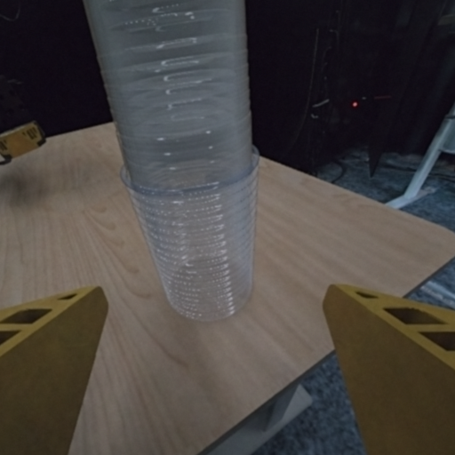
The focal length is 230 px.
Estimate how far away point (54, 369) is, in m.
0.071
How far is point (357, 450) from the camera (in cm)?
54.8
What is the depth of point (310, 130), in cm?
132.8
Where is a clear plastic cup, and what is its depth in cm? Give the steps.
Pixel: (152, 70)
Edges: (97, 60), (246, 48)
Apparent span = √((246 - 97)² + (60 - 48)²) = 149 px
Actual span ≈ 5.0 cm
Depth = focal length · actual span / apparent span = 230 · 5.0 / 149 = 7.7 cm
